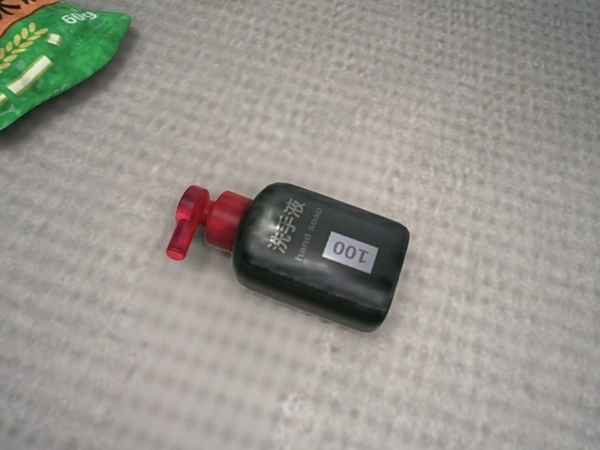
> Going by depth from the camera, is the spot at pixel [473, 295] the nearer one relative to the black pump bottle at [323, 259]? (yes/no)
no
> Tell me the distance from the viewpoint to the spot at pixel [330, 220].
Approximately 19.3 cm.
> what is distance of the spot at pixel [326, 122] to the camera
It's about 26.2 cm away.
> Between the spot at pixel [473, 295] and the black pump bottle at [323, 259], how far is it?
I'd say 8.5 cm.
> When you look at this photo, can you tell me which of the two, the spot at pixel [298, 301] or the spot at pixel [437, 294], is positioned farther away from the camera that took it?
It's the spot at pixel [437, 294].
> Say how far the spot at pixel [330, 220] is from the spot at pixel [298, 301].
Best guess: 3.7 cm.
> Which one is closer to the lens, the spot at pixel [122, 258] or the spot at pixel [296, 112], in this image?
Going with the spot at pixel [122, 258].
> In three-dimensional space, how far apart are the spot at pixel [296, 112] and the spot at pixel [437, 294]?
Roughly 12.9 cm.
